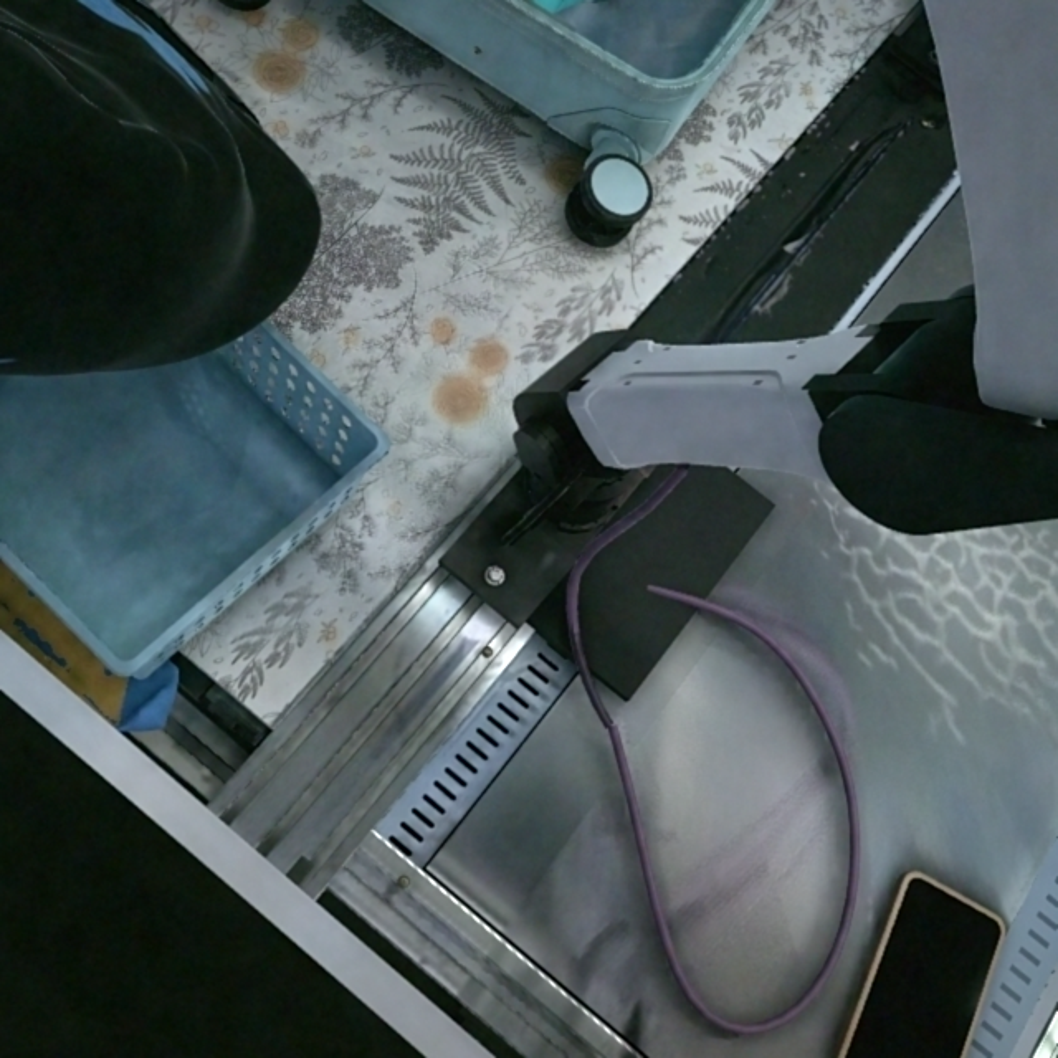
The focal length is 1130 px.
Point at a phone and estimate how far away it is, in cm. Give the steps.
Position in the image: (898, 987)
Edge pixels: (866, 961), (983, 1004)
Size in pixels = √((983 − 866)² + (1004 − 961)²) = 125 px
Actual size ≈ 8.1 cm
Depth = focal length × actual size ÷ size in pixels = 1130 × 8.1 ÷ 125 = 73.2 cm
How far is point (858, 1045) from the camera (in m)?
0.70
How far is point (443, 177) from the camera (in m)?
0.87
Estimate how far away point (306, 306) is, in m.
0.82
